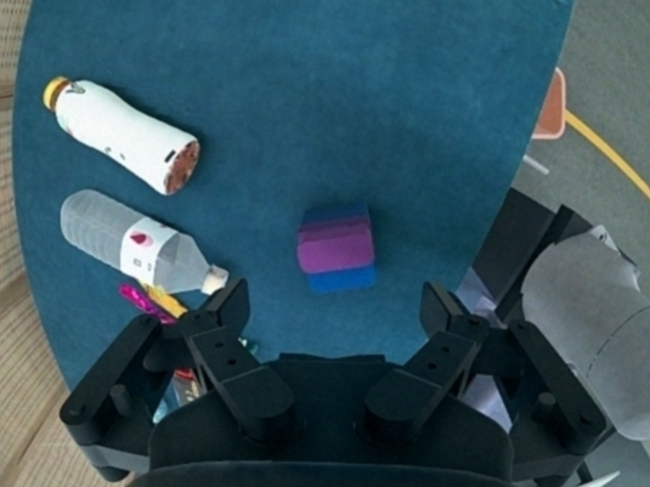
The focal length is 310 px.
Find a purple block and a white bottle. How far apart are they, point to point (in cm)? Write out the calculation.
Purple block: pixel (334, 253), depth ≈ 25.1 cm
White bottle: pixel (141, 136), depth ≈ 22.3 cm
Gap in the image plane ≈ 20.5 cm
Depth gap = 25.1 − 22.3 = 2.8 cm
Distance = √(gap in the image plane² + depth gap²) = √(20.5² + 2.8²) = 20.7 cm
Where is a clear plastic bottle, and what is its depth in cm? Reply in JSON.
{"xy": [113, 244], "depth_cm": 26.5}
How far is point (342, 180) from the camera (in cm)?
30.3
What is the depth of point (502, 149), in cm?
28.6
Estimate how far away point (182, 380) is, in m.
0.394
